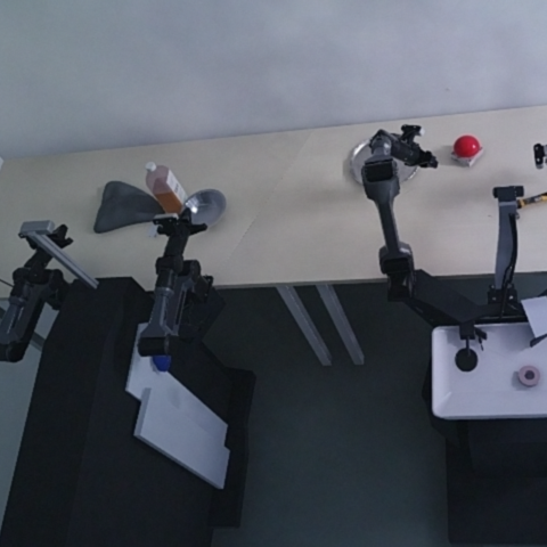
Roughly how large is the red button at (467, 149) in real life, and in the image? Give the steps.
True size ≈ 10.3 cm
Edge pixels: (453, 143), (480, 156)
Size in pixels = √((480 - 453)² + (156 - 143)²) = 30 px
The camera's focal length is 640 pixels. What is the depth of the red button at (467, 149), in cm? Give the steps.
Distance = focal length · true size / size in pixels = 640 · 10.3 / 30 = 219.7 cm
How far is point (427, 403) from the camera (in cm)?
249.5
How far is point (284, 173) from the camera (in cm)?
236.1
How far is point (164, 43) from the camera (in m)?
2.155
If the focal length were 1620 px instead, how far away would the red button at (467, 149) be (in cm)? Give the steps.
Distance = focal length · true size / size in pixels = 1620 · 10.3 / 30 = 556.2 cm
